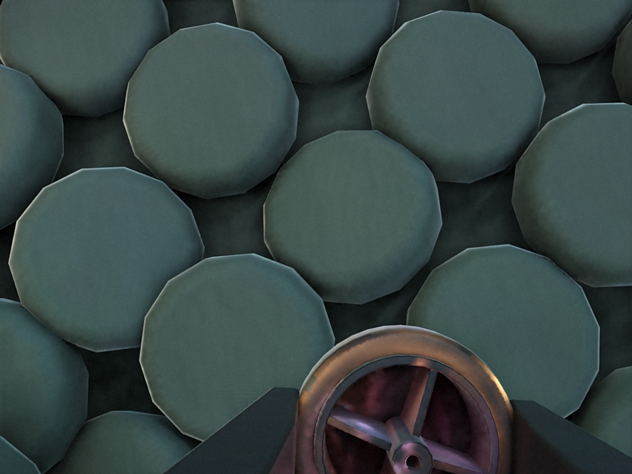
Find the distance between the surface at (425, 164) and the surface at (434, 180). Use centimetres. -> 0.5 centimetres
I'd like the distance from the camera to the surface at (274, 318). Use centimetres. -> Maybe 15.2 centimetres.
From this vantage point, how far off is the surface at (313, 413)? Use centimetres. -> Somewhere near 10.0 centimetres.
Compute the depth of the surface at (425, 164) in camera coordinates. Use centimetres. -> 16.9 centimetres from the camera.
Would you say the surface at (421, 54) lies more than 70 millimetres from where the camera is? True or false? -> True.
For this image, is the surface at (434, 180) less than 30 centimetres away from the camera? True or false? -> True.
